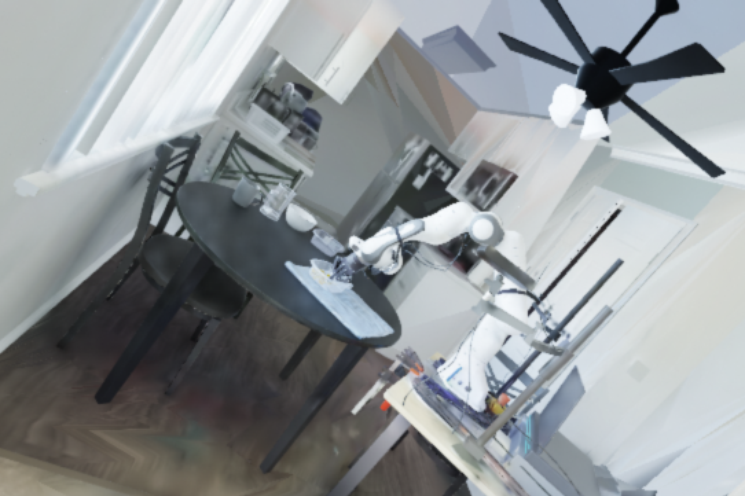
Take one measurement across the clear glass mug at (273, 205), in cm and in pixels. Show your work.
Real size ≈ 17.5 cm
Edge pixels: (266, 216), (287, 187)
Apparent size = √((287 - 266)² + (216 - 187)²) = 36 px
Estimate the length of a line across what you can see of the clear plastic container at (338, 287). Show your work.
Real size ≈ 17.5 cm
Edge pixels: (310, 259), (342, 291)
Apparent size = √((342 - 310)² + (291 - 259)²) = 45 px
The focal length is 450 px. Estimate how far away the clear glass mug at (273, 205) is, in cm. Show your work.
Depth = focal length · real size / apparent size = 450 · 17.5 / 36 = 218.8 cm
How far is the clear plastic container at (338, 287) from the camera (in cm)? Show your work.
Depth = focal length · real size / apparent size = 450 · 17.5 / 45 = 175.0 cm
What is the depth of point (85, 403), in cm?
155.5
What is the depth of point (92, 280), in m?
2.09
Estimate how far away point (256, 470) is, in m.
1.82
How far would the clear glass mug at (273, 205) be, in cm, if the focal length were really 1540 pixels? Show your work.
Depth = focal length · real size / apparent size = 1540 · 17.5 / 36 = 748.6 cm
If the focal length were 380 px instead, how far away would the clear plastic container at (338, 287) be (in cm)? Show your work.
Depth = focal length · real size / apparent size = 380 · 17.5 / 45 = 147.8 cm
